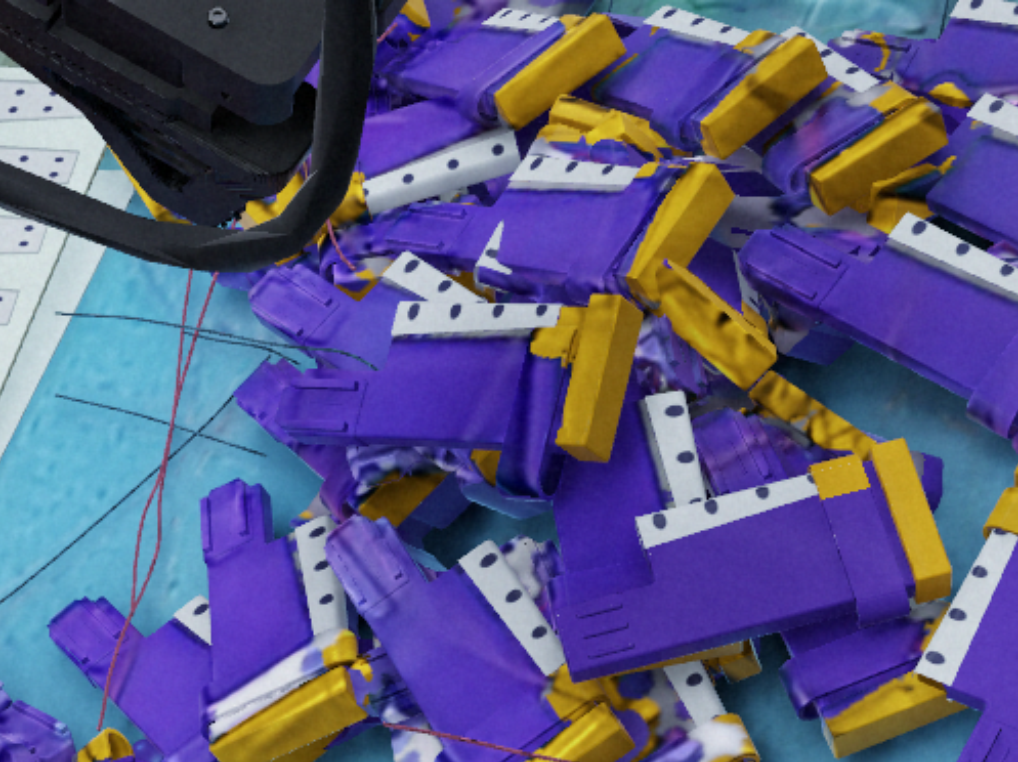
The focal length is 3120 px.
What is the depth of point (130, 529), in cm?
78.0
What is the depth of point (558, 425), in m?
0.672
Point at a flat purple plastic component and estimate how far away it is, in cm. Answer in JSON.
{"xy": [597, 244], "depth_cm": 70.4}
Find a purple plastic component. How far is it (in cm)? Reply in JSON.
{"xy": [877, 558], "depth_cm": 65.6}
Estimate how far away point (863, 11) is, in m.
0.802
